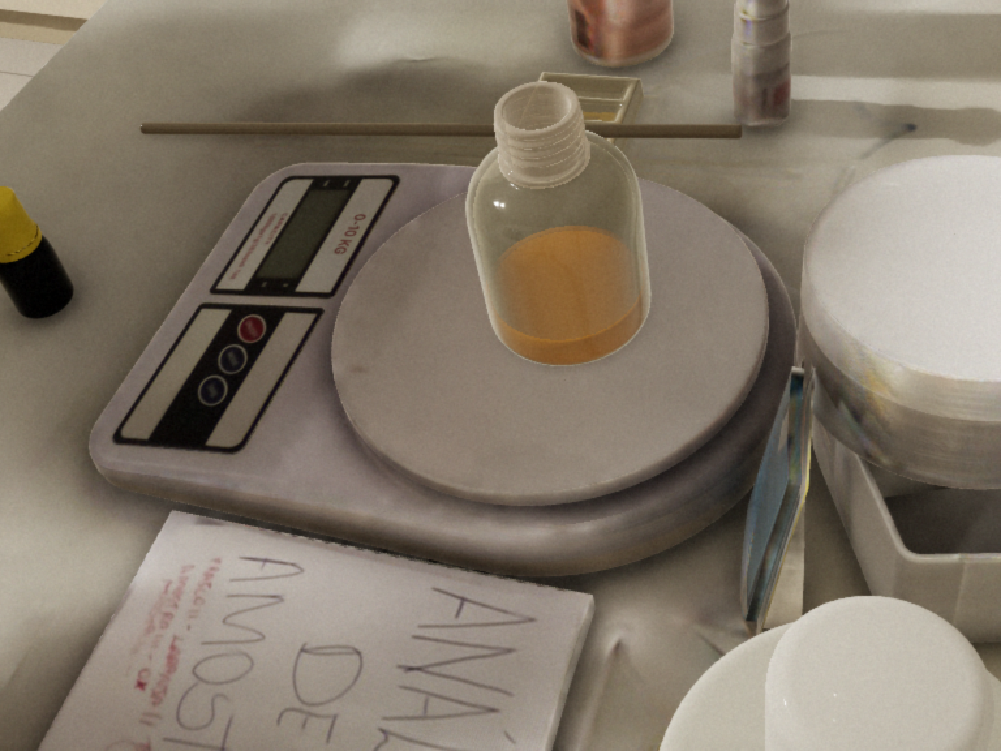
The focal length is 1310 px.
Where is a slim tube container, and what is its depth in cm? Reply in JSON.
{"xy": [772, 69], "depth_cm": 52.7}
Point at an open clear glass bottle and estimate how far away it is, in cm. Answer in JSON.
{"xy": [555, 252], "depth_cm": 38.8}
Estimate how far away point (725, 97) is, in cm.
57.0
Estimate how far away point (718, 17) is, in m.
0.610
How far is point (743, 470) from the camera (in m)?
0.413
